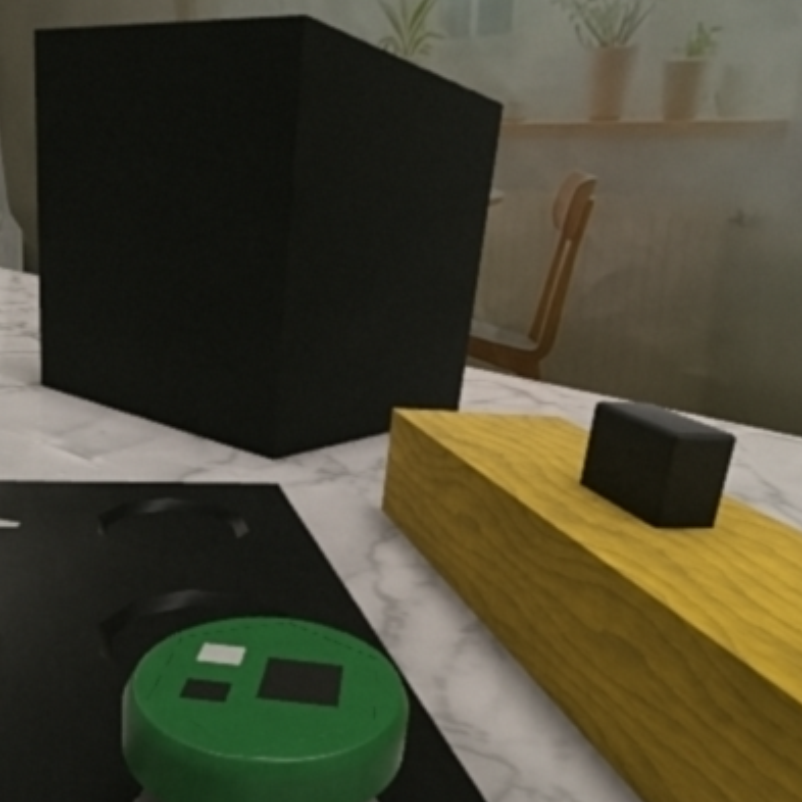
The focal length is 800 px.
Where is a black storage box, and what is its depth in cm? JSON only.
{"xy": [337, 284], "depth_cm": 29.7}
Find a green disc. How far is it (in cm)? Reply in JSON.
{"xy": [239, 754], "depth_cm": 7.7}
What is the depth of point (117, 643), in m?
0.148
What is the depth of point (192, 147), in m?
0.285
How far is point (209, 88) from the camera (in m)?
0.275
